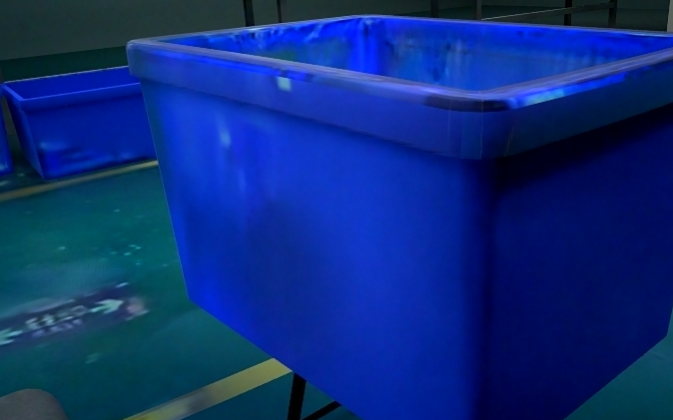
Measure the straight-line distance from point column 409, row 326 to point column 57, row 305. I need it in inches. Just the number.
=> 43.7
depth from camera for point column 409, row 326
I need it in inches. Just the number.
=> 19.4
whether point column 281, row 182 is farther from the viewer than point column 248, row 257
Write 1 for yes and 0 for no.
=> 0
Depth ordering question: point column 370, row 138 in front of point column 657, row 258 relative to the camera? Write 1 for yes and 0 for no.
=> 1
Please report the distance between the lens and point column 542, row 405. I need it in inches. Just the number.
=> 21.1
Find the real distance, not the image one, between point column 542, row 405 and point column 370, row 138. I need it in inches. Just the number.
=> 10.5
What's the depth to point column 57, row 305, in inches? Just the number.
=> 54.9
